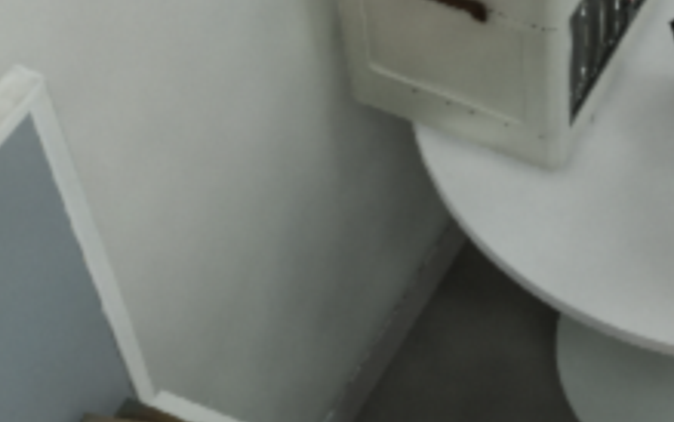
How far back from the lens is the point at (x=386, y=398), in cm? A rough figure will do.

Estimated at 286 centimeters.

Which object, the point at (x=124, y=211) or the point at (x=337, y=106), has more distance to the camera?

That's the point at (x=337, y=106).

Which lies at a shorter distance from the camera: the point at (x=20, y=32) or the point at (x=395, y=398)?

That's the point at (x=20, y=32).

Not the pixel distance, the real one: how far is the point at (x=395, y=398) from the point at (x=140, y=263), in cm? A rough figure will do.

About 93 centimeters.

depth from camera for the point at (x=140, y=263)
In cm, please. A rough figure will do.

It's 201 centimeters away.

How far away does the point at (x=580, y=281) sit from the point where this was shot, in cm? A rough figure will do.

I'd say 206 centimeters.

